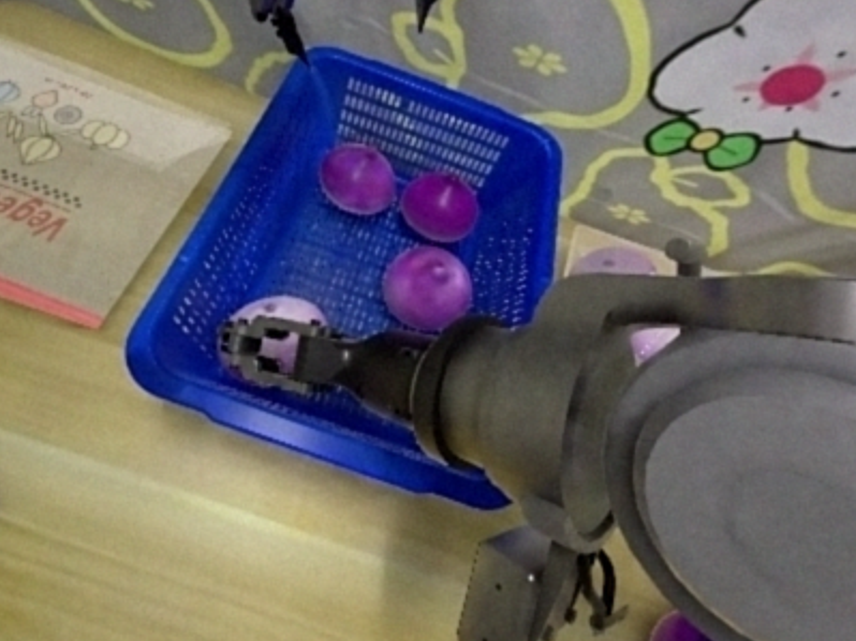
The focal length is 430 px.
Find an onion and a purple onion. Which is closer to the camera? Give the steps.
Onion: pixel (428, 286), depth ≈ 36.6 cm
Purple onion: pixel (451, 213), depth ≈ 41.2 cm
Depths: 36.6 < 41.2
Closer: onion
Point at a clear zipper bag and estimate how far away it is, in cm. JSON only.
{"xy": [22, 148], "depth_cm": 39.0}
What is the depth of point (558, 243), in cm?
50.8
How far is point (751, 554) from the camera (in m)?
0.09
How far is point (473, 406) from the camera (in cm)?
17.0
